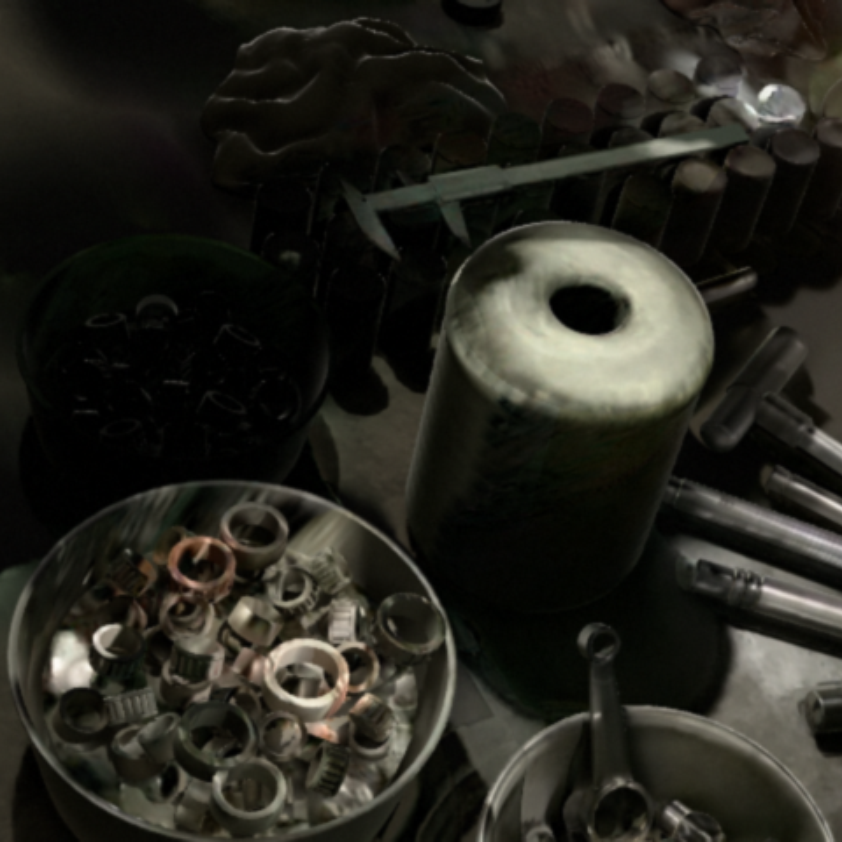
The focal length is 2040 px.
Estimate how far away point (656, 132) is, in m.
1.70
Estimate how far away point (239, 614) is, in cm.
122.6
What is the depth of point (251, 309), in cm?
147.3
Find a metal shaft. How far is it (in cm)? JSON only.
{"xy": [772, 597], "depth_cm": 142.6}
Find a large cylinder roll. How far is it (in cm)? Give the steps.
Pixel: (534, 434)
Edges: (478, 599), (616, 231)
Apparent size = sqrt((616 - 478)^2 + (599 - 231)^2) = 393 px
Physical size: about 26.6 cm
Distance from the camera = focal length * physical size / apparent size = 2040 * 26.6 / 393 = 138.1 cm
